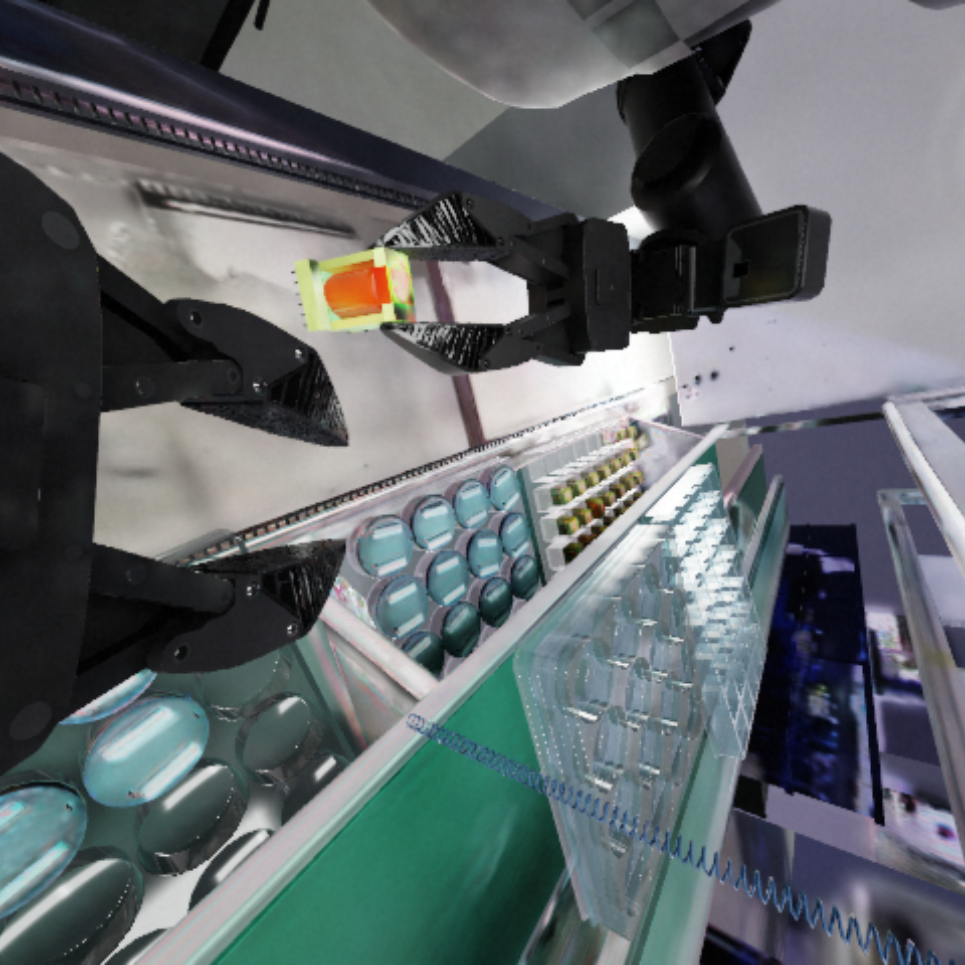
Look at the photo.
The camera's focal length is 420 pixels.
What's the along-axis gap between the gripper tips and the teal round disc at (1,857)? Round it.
The teal round disc at (1,857): 2 cm.

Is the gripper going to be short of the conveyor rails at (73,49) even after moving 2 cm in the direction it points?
yes

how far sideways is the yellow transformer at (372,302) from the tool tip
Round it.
Should be 1 cm right.

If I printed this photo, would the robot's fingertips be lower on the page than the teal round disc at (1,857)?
No.

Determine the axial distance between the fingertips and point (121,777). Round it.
Estimated 6 cm.

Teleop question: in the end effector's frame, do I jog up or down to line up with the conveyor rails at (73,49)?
Go up.

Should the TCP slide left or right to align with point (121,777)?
Should be left.

